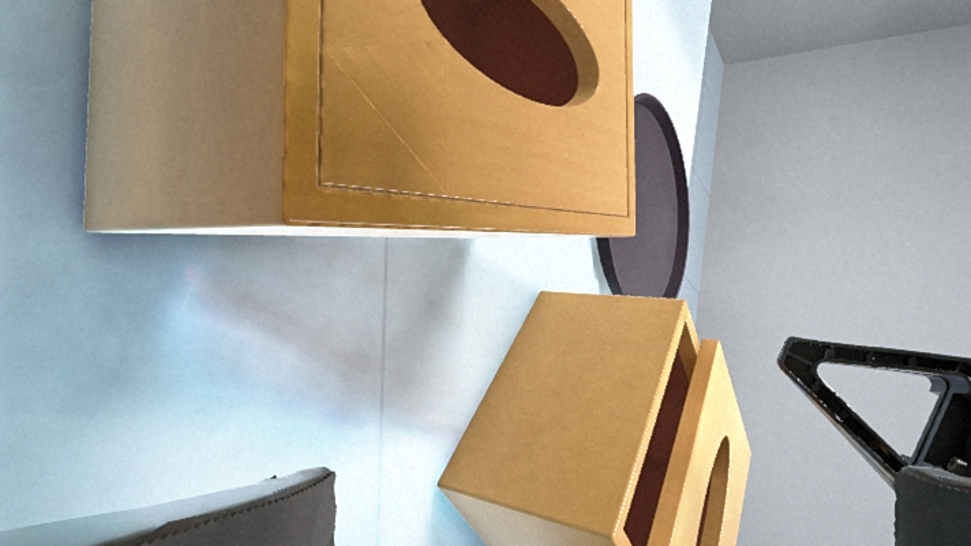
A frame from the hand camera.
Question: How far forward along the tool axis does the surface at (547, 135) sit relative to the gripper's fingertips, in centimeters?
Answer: Along the tool axis, the surface at (547, 135) sits beyond the tool tip by 10.9 centimeters.

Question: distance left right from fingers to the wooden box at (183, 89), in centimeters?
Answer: The off-center distance of the wooden box at (183, 89) from the gripper centerline is 8.3 centimeters left.

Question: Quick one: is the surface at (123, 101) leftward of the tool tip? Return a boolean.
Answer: True

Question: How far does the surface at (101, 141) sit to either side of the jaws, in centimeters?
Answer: The sideways correction needed to align the end effector with the surface at (101, 141) is 11.5 centimeters left.

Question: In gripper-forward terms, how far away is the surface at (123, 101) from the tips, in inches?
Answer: The surface at (123, 101) lies ahead of the gripper tips, along the gripper axis, by 2.7 inches.

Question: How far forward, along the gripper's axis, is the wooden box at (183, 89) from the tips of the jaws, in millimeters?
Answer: The approach-axis offset between the TCP and the wooden box at (183, 89) is 52 millimeters.

